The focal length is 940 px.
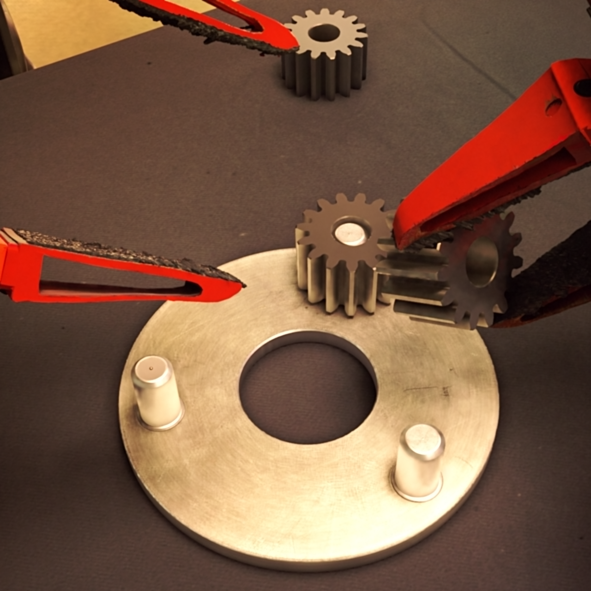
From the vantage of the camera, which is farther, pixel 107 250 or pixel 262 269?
pixel 262 269

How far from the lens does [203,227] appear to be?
1.340ft

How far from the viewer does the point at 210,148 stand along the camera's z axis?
0.442m

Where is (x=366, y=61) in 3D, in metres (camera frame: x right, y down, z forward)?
(0.035, -0.116, 0.468)

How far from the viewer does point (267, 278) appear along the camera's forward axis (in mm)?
377

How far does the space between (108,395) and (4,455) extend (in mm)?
42

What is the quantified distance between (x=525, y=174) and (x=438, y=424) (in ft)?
0.348

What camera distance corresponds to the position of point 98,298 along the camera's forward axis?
9.35 inches

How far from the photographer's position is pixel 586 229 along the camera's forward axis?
297 millimetres

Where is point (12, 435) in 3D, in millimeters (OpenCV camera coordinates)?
(-102, 50, 341)

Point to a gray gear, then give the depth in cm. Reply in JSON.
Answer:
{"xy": [334, 46], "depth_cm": 45.0}

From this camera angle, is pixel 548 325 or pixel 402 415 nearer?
pixel 402 415

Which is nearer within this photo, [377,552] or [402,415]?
[377,552]

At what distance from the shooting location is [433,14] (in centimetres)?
51.1

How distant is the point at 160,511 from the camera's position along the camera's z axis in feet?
1.046

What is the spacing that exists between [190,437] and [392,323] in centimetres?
8.9

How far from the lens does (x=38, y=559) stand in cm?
31.0

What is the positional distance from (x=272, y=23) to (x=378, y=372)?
0.473 feet
